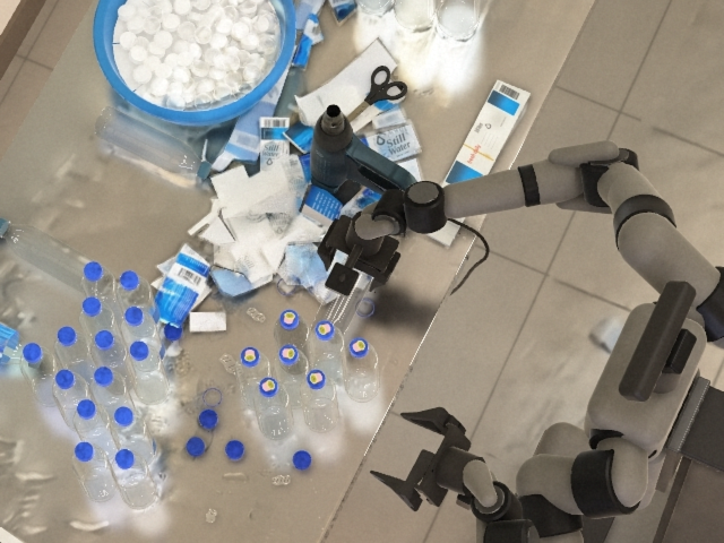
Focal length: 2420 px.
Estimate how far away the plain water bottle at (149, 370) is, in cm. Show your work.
Real size ≈ 5.5 cm
Edge pixels: (130, 378), (163, 366)
Apparent size = √((163 - 130)² + (378 - 366)²) = 35 px
Depth = focal length · real size / apparent size = 2420 · 5.5 / 35 = 380.3 cm
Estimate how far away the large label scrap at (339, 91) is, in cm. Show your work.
Real size ≈ 18.6 cm
Edge pixels: (303, 117), (392, 55)
Apparent size = √((392 - 303)² + (117 - 55)²) = 108 px
Depth = focal length · real size / apparent size = 2420 · 18.6 / 108 = 416.8 cm
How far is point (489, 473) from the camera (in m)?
3.244
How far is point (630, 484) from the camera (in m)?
3.329
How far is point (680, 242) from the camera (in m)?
3.395
